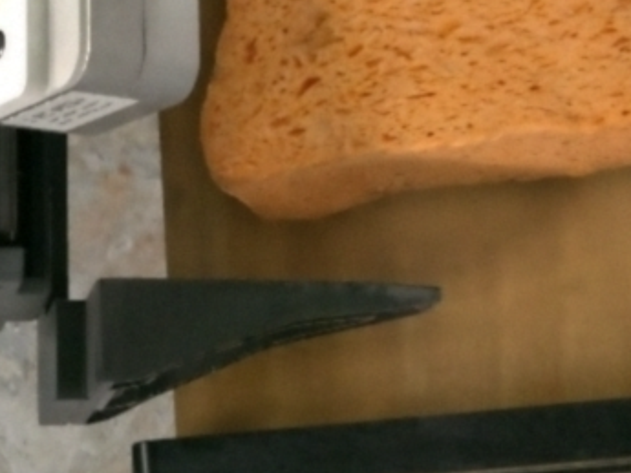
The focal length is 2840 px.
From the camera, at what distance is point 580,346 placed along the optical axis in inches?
23.53

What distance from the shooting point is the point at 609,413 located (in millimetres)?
570

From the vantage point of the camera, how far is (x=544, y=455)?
57.1 cm

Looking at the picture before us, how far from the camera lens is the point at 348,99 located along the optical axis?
1.924ft

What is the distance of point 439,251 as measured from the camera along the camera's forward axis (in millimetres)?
608

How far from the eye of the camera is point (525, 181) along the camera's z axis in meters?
0.606

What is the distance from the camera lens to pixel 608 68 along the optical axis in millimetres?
576

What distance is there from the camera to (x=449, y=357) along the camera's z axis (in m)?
0.603

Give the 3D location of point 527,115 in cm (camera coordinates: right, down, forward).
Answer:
(4.3, -2.4, 57.6)

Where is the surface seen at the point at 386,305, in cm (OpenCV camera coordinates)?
(1.4, 1.4, 57.3)

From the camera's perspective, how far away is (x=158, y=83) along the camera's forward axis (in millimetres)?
493
